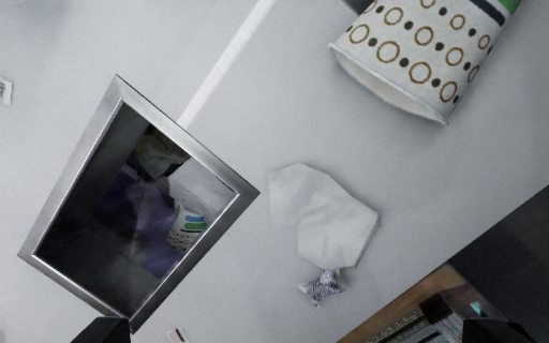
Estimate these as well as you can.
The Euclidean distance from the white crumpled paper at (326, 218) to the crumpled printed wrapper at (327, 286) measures 0.083 meters.
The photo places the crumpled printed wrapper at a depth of 0.261 meters.
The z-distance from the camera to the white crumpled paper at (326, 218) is 0.244 meters.
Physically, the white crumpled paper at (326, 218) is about 0.128 meters in length.
